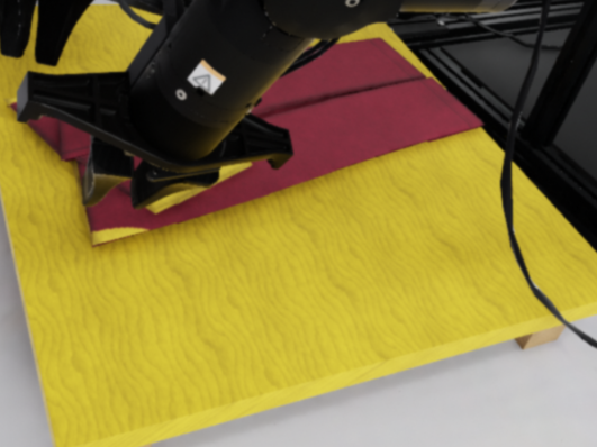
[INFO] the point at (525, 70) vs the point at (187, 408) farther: the point at (525, 70)
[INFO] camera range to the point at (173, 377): 45 cm
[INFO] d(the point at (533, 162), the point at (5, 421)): 67 cm
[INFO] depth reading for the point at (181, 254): 52 cm
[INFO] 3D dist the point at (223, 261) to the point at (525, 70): 69 cm
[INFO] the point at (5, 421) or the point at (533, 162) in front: the point at (5, 421)
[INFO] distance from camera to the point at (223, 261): 52 cm
